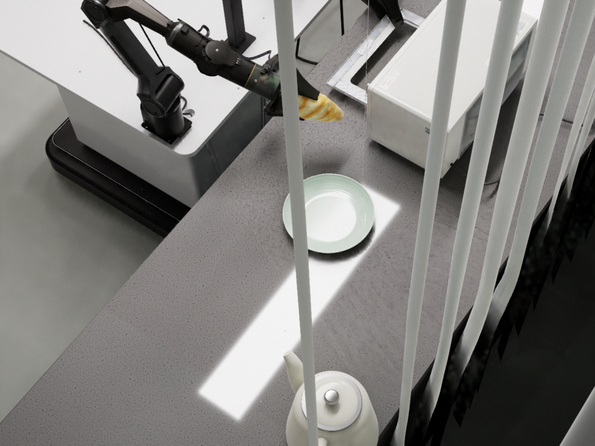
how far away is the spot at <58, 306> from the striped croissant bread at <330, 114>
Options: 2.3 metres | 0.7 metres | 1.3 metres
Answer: 1.3 metres
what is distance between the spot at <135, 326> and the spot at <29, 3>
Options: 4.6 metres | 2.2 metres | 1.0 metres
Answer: 1.0 metres
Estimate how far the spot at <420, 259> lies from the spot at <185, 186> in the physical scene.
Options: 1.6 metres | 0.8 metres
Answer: 1.6 metres
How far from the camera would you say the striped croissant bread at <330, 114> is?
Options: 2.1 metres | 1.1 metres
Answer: 2.1 metres
